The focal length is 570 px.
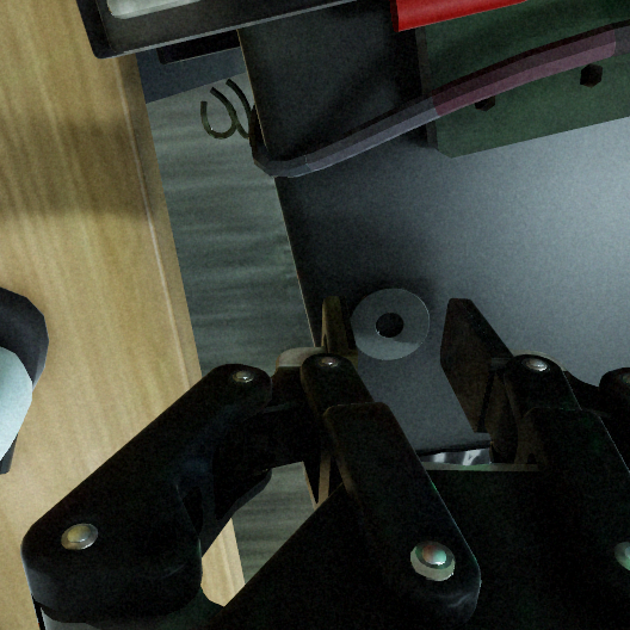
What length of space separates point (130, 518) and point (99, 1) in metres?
0.096

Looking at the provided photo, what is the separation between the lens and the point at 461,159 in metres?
0.160

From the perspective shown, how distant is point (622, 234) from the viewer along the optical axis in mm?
170

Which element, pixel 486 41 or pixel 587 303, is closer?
pixel 486 41

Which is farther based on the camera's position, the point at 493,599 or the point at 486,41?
the point at 486,41

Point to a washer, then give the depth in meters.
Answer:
[366,315], 0.177 meters

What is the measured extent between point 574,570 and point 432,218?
4.32 inches

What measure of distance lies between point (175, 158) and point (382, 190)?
2.703 ft

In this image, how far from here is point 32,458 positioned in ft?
0.993

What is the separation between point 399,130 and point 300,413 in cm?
7.1

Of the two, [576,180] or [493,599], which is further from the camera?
[576,180]

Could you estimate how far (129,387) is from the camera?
286 mm

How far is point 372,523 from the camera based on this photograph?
7.7 centimetres

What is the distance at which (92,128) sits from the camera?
0.233 meters

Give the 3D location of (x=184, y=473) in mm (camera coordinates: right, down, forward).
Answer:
(-22, 26, 94)

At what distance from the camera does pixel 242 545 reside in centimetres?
128.0

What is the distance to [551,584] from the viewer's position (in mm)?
76

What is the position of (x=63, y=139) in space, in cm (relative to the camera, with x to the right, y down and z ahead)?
(-10.4, -7.3, 23.4)
